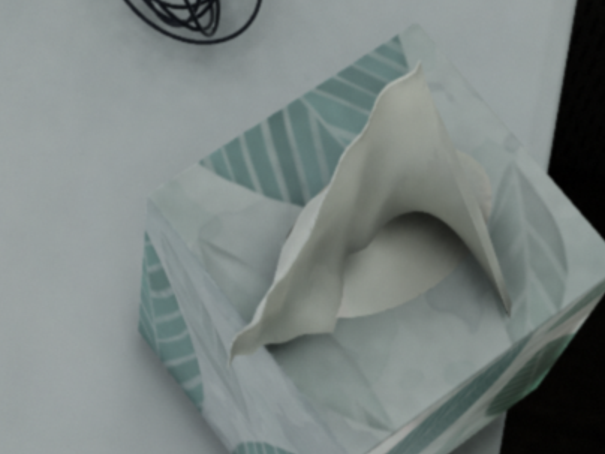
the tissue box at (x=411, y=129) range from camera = 529 mm.
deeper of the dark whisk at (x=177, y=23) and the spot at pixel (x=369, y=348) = The dark whisk at (x=177, y=23).
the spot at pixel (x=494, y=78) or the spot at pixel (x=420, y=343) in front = The spot at pixel (x=420, y=343).
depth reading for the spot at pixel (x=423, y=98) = 525 mm.
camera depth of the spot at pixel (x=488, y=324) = 571 mm.
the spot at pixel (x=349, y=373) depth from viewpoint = 559 mm.
